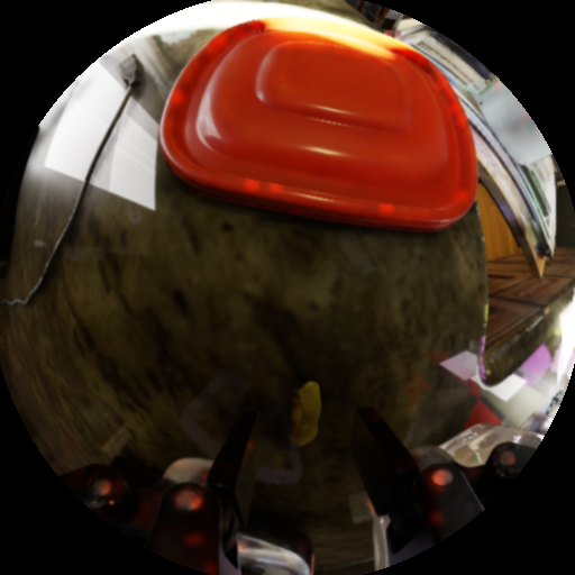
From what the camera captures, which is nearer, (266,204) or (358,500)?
(266,204)

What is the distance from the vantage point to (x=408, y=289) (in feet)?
0.238

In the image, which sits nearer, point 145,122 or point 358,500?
point 145,122

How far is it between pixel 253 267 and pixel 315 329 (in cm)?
3.2

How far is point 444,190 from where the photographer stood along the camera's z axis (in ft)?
0.217

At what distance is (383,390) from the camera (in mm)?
77

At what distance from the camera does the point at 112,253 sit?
2.78 inches

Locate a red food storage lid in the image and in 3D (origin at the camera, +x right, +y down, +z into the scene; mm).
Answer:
(308, 142), at (8, -54, 62)

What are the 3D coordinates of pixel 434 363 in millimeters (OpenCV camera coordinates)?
(70, 36, 76)

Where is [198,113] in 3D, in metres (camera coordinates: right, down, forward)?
(-0.040, -0.078, 0.062)

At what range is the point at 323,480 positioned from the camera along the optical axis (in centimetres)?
8.3

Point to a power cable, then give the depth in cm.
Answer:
[100, 151], 6.0 cm

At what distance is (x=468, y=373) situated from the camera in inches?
3.04

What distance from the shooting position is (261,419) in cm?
7.8

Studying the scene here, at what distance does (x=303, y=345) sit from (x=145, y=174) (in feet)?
0.335

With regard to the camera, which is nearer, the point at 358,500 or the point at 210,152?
the point at 210,152

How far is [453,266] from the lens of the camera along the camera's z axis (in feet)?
0.235

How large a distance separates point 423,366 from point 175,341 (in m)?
0.111

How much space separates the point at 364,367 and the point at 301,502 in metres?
0.120
